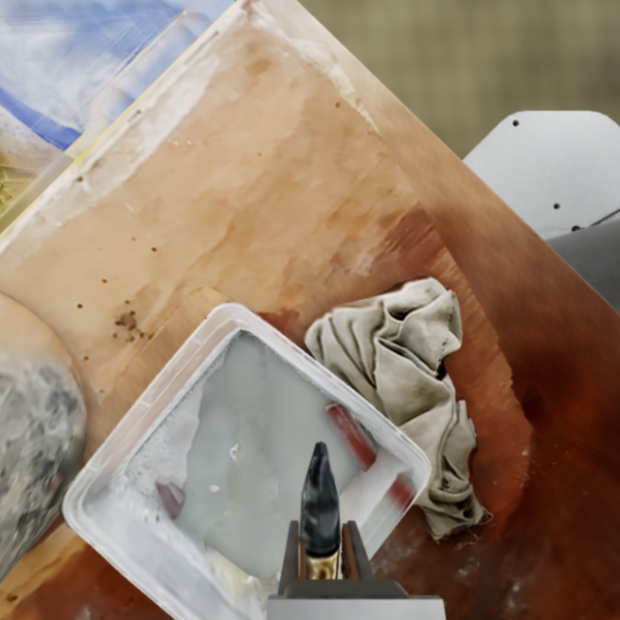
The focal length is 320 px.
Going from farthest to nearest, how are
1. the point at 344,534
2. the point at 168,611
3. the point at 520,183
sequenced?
the point at 520,183 > the point at 168,611 > the point at 344,534

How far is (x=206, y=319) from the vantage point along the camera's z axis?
0.653 feet

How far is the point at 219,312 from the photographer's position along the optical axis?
199 mm

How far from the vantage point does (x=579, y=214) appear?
62.7 centimetres

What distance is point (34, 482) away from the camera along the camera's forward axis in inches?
7.35

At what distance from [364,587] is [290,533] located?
3.41 inches

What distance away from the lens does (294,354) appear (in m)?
0.199

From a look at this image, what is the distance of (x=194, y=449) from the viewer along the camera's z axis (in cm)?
23.5

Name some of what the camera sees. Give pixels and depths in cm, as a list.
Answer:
- paint brush (325,497): 13.2 cm

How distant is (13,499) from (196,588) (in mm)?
123

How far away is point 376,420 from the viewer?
0.199m

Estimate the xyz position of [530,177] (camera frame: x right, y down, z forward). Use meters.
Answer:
(0.432, -0.259, 0.625)

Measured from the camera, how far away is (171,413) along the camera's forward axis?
235mm

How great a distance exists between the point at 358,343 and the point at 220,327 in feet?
0.304

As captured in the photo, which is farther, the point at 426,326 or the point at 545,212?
the point at 545,212

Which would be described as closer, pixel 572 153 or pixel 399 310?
pixel 399 310

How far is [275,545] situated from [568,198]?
2.516ft

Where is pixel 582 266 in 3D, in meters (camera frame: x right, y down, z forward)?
(0.395, -0.063, 0.466)
